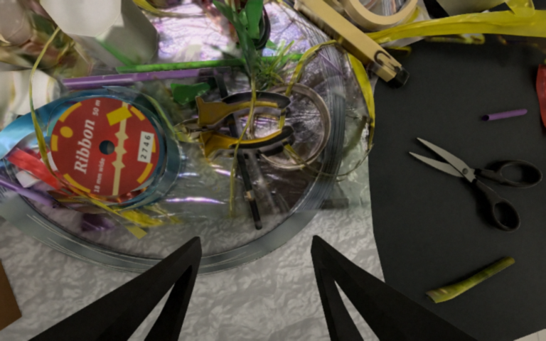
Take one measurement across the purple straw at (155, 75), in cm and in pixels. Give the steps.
Physical size ≈ 15.5 cm
Edge pixels: (61, 83), (230, 70)
Size in the image = √((230 - 61)² + (83 - 70)²) = 169 px
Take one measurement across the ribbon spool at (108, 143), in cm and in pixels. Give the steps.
Physical size ≈ 7.9 cm
Edge pixels: (108, 98), (108, 195)
Size in the image = 195 - 98 = 97 px
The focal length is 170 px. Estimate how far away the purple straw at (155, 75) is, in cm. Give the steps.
Distance from the camera = focal length · physical size / size in the image = 170 · 15.5 / 169 = 15.6 cm
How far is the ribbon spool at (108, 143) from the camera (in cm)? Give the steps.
Distance from the camera = focal length · physical size / size in the image = 170 · 7.9 / 97 = 13.8 cm
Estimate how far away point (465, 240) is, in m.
0.208
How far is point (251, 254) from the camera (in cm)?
18.0
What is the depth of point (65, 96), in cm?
15.0
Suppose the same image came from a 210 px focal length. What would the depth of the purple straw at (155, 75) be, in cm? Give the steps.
Distance from the camera = focal length · physical size / size in the image = 210 · 15.5 / 169 = 19.3 cm
